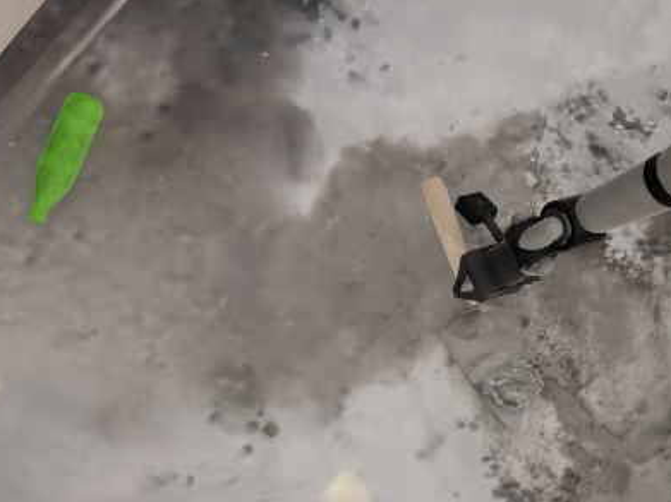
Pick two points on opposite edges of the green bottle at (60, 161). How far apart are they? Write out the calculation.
Real span ≈ 22.4 cm
Edges: (34, 222), (89, 95)
Apparent span = √((89 − 34)² + (222 − 95)²) = 138 px
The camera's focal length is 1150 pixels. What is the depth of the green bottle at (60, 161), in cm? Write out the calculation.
Depth = focal length × real span / apparent span = 1150 × 22.4 / 138 = 186.7 cm
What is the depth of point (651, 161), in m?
1.275
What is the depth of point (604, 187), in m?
1.341
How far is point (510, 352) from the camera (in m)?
1.640
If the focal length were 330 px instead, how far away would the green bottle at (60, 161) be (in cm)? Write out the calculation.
Depth = focal length × real span / apparent span = 330 × 22.4 / 138 = 53.6 cm
